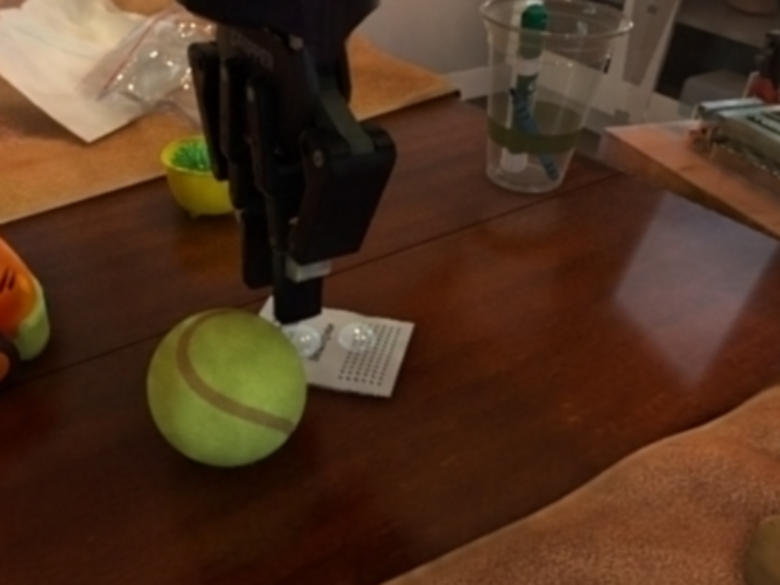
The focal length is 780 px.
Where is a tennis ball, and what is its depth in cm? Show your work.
Position in the image: (215, 362)
Edges: (156, 352), (297, 422)
Span in pixels = √((297 - 156)² + (422 - 352)²) = 157 px
True span ≈ 6.1 cm
Depth = focal length · true span / span in pixels = 780 · 6.1 / 157 = 30.3 cm
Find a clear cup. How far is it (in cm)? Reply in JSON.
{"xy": [547, 91], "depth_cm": 49.0}
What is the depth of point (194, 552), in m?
0.293
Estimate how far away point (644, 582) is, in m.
0.282
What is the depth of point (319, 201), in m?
0.273
